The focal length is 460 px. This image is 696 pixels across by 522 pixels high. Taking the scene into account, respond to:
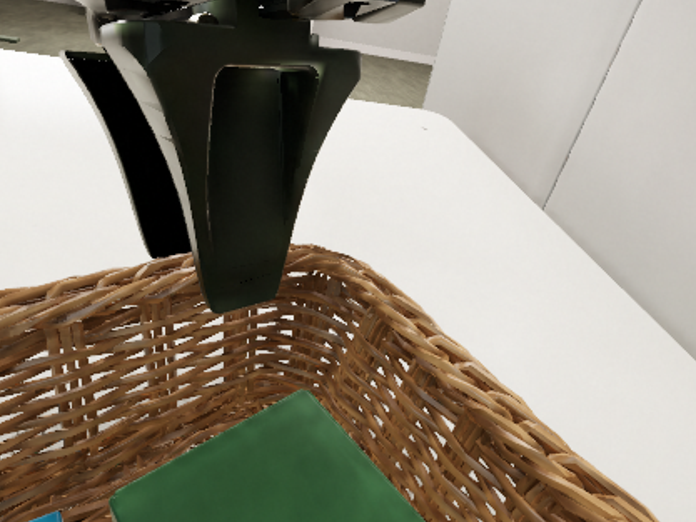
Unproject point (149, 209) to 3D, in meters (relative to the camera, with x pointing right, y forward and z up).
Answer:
(-0.071, 0.164, 0.019)

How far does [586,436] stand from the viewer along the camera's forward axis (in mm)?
210

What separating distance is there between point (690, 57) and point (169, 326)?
1.236 ft

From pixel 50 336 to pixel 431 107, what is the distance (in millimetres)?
730

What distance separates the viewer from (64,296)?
13.4 centimetres

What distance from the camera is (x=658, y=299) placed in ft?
1.089

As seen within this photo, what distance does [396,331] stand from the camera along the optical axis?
6.13 inches

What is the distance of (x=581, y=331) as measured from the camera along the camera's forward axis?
0.276 m

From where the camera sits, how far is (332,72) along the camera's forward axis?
0.108 m

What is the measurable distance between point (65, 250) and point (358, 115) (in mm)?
387

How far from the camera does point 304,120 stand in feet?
0.374

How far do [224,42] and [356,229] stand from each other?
0.793ft

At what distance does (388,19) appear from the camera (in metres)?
0.082

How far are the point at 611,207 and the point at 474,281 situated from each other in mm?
166

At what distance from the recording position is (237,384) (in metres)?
0.172

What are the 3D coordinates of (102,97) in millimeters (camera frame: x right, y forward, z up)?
(-77, 145, 52)

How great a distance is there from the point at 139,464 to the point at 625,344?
0.262 m

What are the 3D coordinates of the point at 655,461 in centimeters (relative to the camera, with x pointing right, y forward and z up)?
(13.6, 20.6, -8.8)
